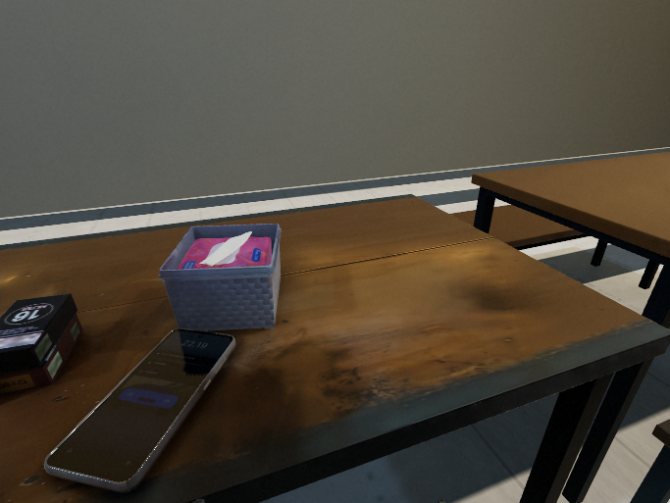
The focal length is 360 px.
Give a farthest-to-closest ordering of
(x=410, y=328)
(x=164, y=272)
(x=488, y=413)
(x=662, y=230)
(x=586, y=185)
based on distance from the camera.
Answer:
(x=586, y=185)
(x=662, y=230)
(x=410, y=328)
(x=164, y=272)
(x=488, y=413)

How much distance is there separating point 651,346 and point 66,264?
0.83m

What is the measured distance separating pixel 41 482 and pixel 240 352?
7.29 inches

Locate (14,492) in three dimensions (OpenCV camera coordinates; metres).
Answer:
(-0.238, 0.179, 0.268)

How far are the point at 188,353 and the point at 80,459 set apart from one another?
0.411 feet

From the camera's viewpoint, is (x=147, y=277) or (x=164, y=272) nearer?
(x=164, y=272)

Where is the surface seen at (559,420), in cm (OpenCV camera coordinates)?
(33.2, 25.0, 53.0)

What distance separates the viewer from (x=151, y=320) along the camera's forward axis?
45.9 cm

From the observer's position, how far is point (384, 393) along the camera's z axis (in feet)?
1.14

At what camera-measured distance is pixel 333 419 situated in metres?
0.32

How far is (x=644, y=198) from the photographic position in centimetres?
87.8

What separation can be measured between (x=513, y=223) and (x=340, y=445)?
1.53 m

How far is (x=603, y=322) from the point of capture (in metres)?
0.44

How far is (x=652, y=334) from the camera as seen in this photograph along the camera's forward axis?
1.377 ft

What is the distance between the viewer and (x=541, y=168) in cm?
117.2

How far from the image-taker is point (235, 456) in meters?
0.29

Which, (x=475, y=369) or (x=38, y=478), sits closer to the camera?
(x=38, y=478)
